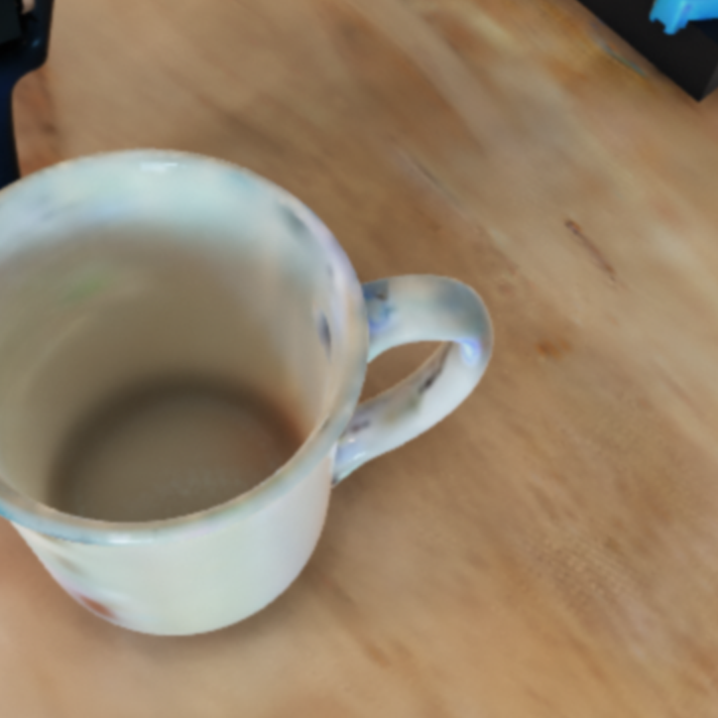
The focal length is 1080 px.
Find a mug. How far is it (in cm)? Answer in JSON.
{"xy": [154, 497], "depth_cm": 27.3}
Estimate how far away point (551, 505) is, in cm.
29.6
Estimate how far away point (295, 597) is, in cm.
27.4
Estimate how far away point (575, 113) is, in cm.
35.8
